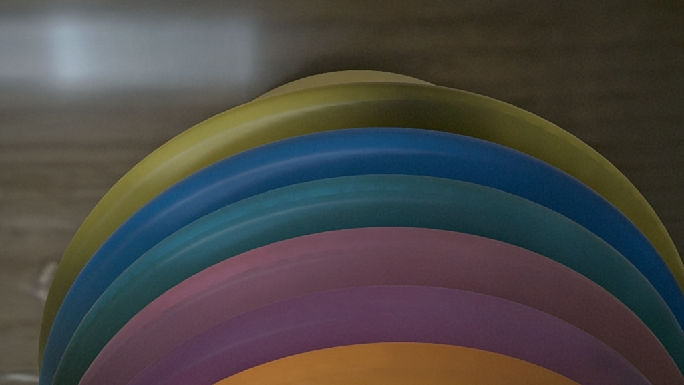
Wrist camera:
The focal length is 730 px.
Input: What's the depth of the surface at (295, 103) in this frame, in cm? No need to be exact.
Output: about 8 centimetres
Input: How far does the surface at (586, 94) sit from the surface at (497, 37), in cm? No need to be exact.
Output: about 2 centimetres
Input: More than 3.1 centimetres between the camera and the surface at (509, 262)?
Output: yes
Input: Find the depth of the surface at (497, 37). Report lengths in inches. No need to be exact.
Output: about 5 inches
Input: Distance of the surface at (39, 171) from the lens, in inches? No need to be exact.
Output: about 5 inches
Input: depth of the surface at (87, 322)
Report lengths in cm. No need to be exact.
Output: about 7 centimetres
